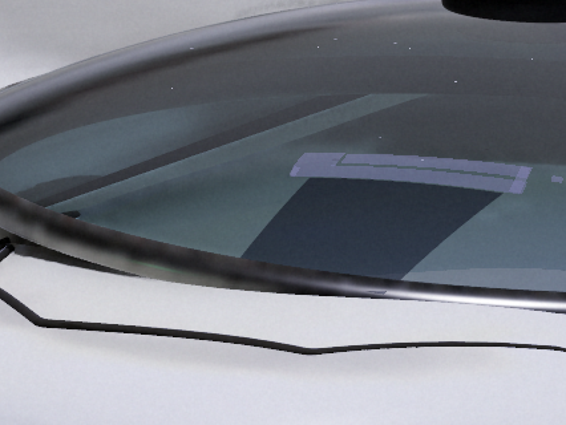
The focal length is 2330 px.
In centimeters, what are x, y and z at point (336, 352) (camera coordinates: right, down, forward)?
(0.7, 1.7, 28.3)

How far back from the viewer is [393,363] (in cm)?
28.1

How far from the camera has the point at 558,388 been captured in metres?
0.280

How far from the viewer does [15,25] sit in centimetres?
57.8

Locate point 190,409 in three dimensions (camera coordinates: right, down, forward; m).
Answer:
(-0.011, 0.024, 0.277)

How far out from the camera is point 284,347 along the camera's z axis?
0.931 feet

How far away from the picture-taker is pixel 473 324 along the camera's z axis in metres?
0.287

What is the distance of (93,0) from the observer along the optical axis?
0.621 metres

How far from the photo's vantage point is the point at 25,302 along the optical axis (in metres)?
0.307

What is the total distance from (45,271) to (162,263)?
0.067ft

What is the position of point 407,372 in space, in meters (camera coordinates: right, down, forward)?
(0.015, 0.019, 0.279)

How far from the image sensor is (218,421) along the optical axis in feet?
0.904

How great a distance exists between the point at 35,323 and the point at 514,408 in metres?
0.064

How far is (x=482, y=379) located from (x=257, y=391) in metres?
0.027

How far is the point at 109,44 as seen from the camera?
557mm
